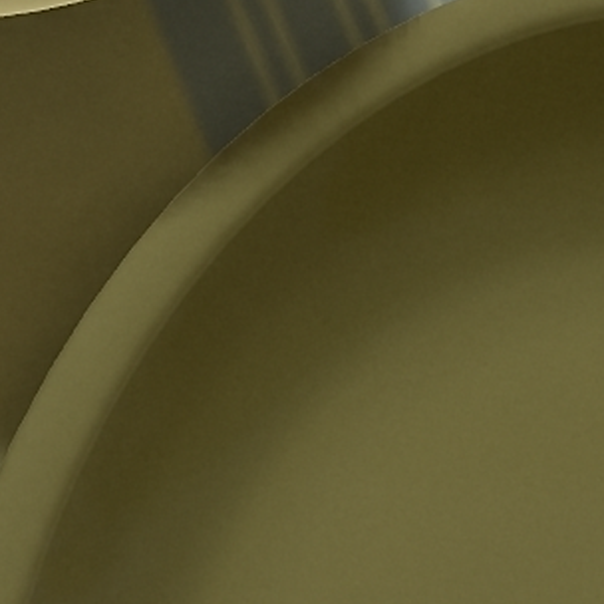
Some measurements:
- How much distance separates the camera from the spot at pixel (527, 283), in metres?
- 0.174 m
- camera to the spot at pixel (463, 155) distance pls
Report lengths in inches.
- 6.1 in
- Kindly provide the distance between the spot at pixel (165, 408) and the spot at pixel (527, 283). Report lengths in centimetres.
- 6.3 cm
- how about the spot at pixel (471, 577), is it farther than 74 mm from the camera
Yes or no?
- Yes
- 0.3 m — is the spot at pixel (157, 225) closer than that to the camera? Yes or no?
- Yes
